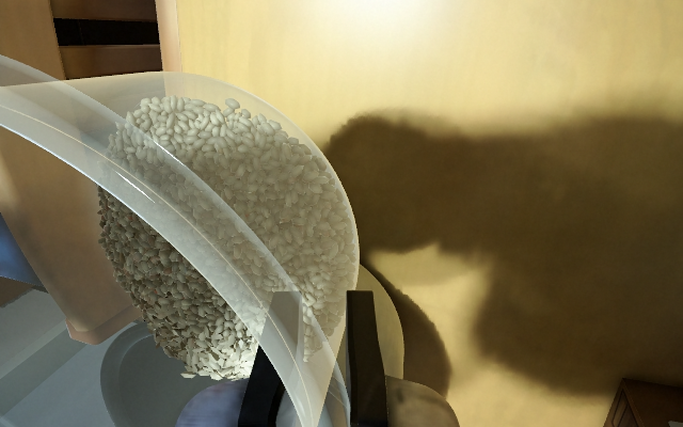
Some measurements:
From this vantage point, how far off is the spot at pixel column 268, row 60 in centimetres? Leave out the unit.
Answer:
30.1
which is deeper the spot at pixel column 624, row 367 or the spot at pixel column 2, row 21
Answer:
spot at pixel column 624, row 367
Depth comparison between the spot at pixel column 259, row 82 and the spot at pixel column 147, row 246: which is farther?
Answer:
spot at pixel column 259, row 82
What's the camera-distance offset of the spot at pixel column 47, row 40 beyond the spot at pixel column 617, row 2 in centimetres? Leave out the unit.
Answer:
6.5
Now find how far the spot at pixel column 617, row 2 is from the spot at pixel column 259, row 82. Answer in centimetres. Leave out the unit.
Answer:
24.9
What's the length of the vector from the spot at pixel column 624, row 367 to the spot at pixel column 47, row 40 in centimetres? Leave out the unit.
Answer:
54.9
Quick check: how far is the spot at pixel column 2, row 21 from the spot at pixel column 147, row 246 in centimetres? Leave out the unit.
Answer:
25.3
